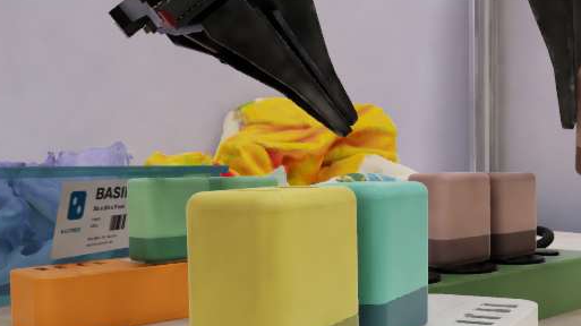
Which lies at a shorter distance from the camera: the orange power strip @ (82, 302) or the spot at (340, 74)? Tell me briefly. Closer: the orange power strip @ (82, 302)
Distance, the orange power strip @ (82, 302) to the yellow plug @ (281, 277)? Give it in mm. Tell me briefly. They're about 249 millimeters apart.
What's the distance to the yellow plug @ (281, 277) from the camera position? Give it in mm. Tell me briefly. Looks like 156 millimeters.
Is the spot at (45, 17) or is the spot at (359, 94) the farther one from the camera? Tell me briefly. Looks like the spot at (359, 94).
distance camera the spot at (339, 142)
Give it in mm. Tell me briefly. 861 millimeters, roughly.
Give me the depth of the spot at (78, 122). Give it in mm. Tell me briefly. I'd say 795 millimeters.
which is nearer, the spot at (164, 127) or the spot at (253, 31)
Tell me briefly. The spot at (253, 31) is nearer.
